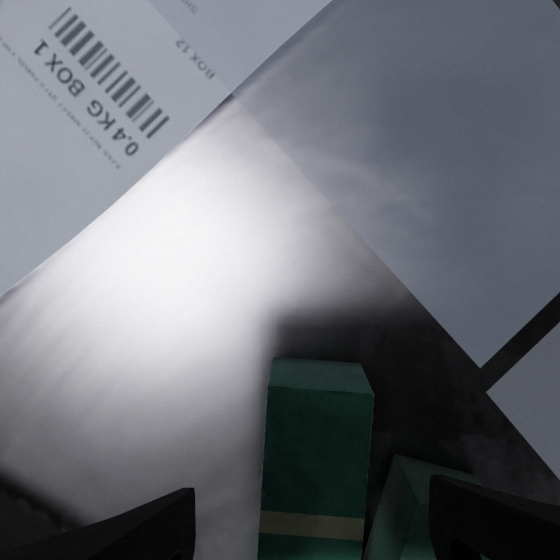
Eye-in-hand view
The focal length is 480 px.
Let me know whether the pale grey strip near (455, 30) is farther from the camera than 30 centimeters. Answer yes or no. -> No
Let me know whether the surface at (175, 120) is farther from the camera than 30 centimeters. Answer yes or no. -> No
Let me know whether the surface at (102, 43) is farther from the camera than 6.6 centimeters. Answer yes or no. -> Yes
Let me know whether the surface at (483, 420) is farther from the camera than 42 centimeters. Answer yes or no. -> No
